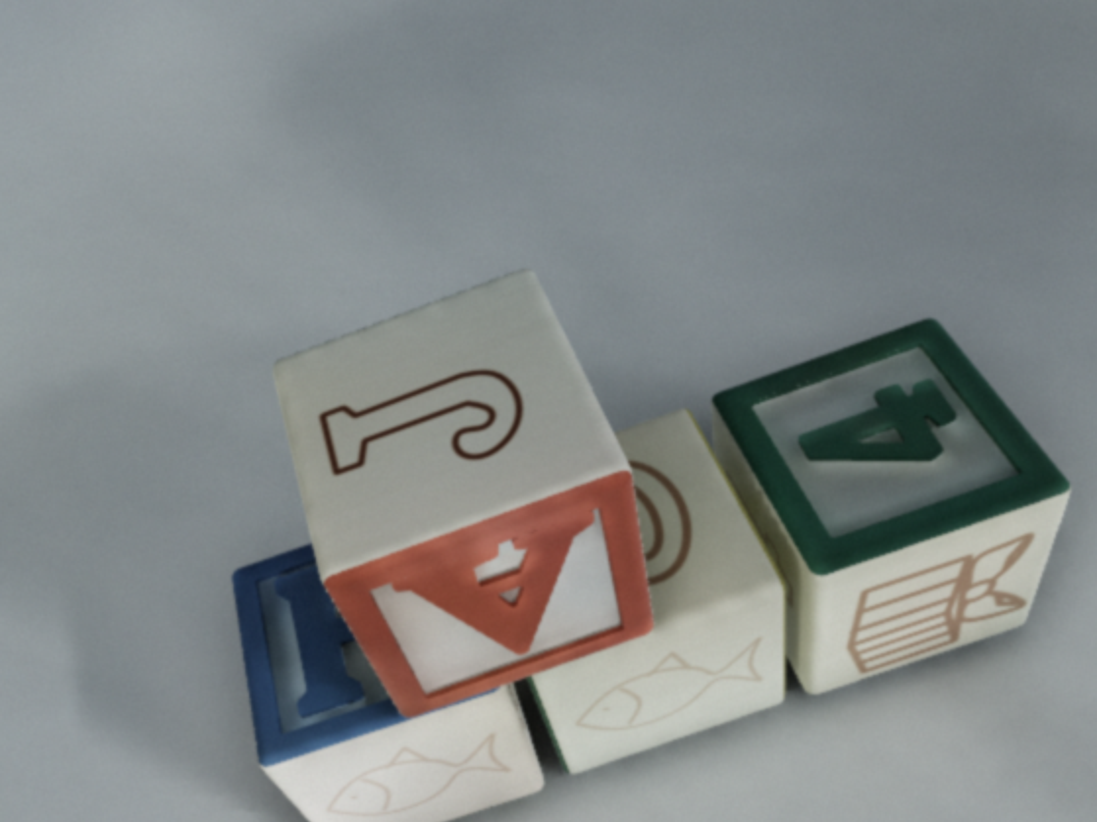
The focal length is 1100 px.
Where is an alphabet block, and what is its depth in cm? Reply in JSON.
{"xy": [405, 479], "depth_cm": 10.4}
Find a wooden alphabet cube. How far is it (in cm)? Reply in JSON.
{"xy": [935, 534], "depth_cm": 12.1}
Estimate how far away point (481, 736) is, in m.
0.131
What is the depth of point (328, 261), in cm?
22.2
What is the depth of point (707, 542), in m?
0.127
